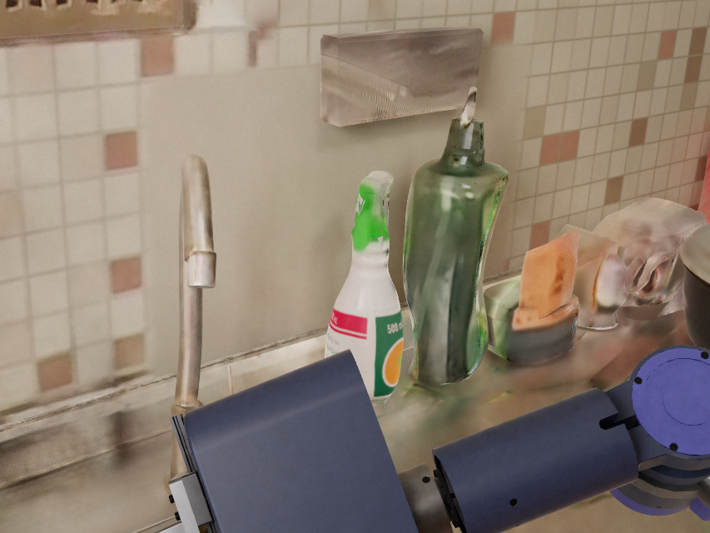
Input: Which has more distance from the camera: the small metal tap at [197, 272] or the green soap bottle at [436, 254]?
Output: The green soap bottle
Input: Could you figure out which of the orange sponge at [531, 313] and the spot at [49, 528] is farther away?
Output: The orange sponge at [531, 313]
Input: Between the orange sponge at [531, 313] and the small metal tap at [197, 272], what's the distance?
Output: 520 millimetres
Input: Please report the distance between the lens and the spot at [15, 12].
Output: 681 millimetres
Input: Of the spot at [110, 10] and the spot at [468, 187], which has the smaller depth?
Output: The spot at [110, 10]
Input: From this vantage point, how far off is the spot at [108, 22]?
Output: 725 millimetres
